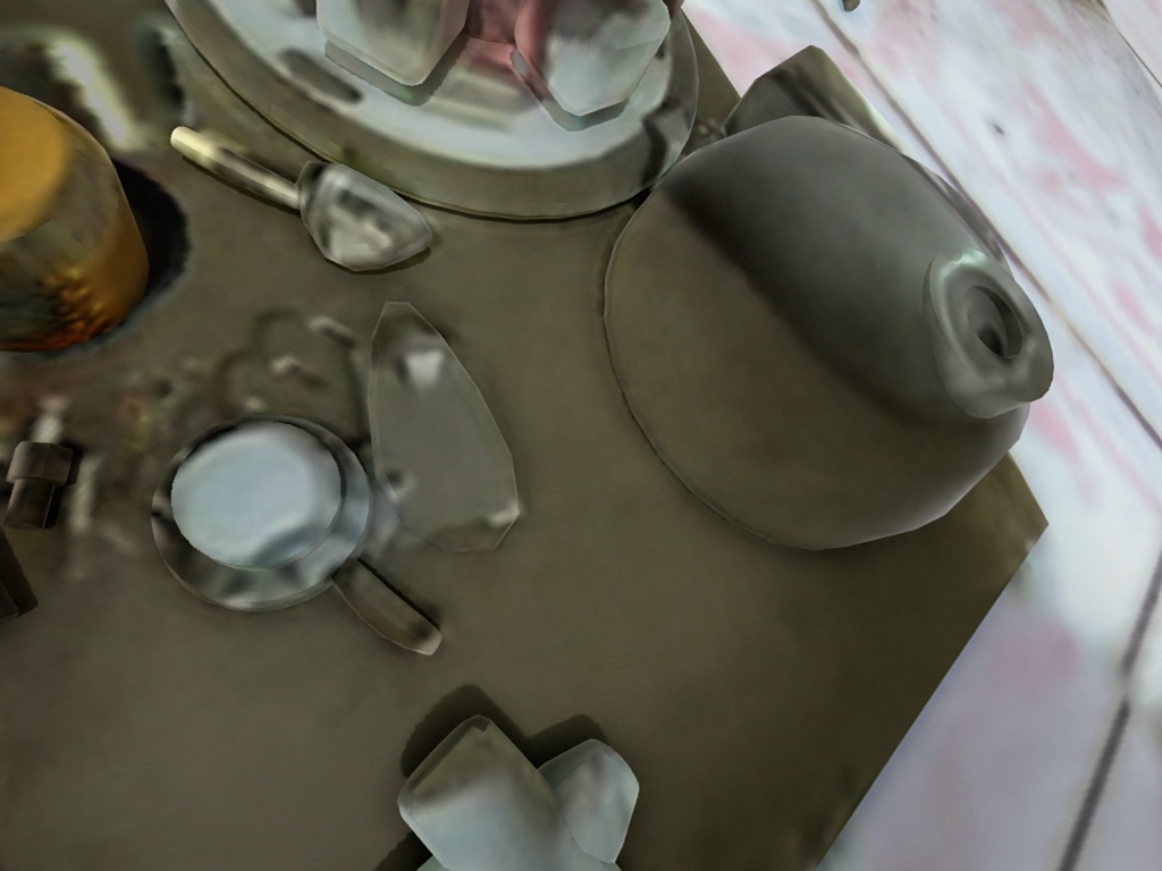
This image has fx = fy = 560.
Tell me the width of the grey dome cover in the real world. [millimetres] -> about 83 millimetres
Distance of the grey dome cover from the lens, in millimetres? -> about 93 millimetres
